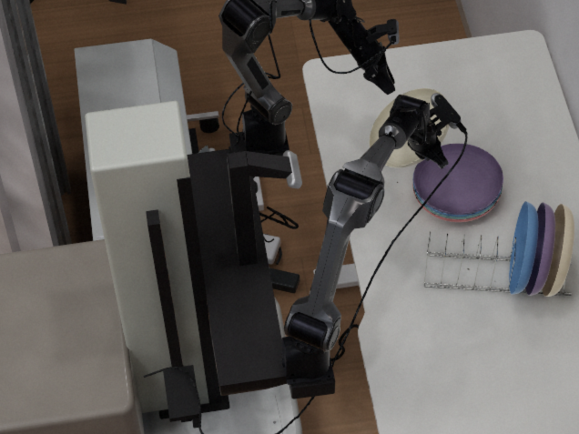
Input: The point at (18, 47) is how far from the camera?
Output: It's 4.09m away.
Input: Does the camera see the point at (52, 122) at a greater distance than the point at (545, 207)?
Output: yes
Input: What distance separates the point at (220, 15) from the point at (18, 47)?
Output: My estimate is 0.75m.
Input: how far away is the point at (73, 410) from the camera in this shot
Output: Its depth is about 3.63m.
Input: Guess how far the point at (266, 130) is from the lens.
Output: Somewhere near 3.77m.
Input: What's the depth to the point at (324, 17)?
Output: That's 3.65m.
